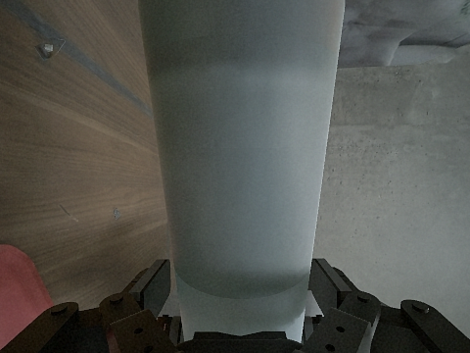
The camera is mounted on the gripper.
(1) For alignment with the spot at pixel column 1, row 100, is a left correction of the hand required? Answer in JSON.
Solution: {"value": true}
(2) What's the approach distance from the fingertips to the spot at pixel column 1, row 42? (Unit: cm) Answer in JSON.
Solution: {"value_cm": 6.9}
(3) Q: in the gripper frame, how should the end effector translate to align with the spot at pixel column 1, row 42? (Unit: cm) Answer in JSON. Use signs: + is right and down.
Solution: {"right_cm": -20.9, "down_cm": -17.1}
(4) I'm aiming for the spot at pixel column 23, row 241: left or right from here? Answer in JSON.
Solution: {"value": "left"}
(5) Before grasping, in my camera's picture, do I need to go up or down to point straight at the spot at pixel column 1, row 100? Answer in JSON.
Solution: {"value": "up"}
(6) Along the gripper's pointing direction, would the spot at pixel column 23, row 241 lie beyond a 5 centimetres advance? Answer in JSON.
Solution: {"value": true}
